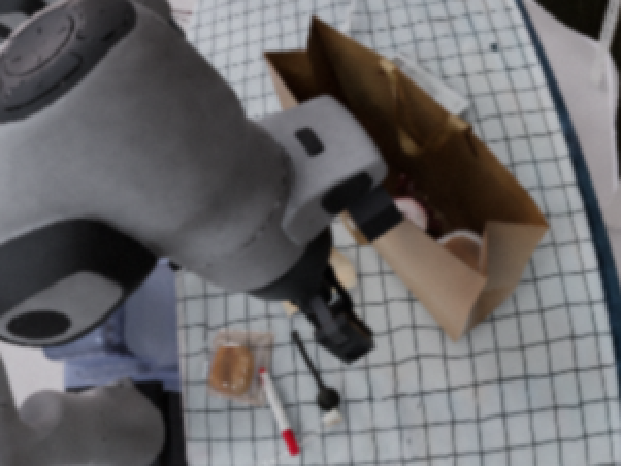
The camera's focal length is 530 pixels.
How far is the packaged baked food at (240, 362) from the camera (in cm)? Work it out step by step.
Physical size: about 11.7 cm
Edges: (230, 401), (249, 330)
Size in pixels = sqrt((249 - 230)^2 + (401 - 330)^2) = 73 px
Distance from the camera = focal length * physical size / size in pixels = 530 * 11.7 / 73 = 84.9 cm
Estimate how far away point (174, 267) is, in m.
0.314
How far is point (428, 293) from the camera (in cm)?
71.3
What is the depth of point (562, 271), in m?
0.735
